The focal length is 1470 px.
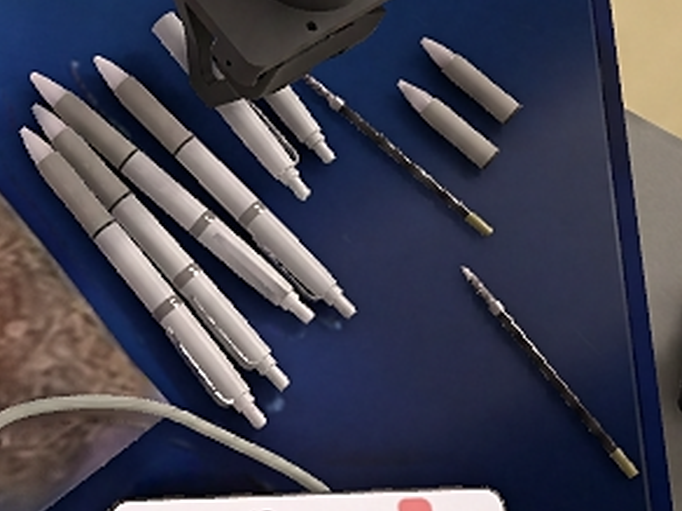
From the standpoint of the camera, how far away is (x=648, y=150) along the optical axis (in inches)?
57.56

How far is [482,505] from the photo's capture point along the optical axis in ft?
1.883

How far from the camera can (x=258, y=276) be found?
0.575 m

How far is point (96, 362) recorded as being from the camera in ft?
1.779

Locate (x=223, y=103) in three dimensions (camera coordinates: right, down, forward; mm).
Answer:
(-47, -61, 588)

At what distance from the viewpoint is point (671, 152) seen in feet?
4.831

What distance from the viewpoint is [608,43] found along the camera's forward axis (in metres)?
0.722

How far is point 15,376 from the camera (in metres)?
0.527

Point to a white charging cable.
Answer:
(131,404)

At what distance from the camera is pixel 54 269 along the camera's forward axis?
55.2 cm

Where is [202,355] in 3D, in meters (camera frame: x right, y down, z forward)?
(-0.052, 0.038, 0.553)
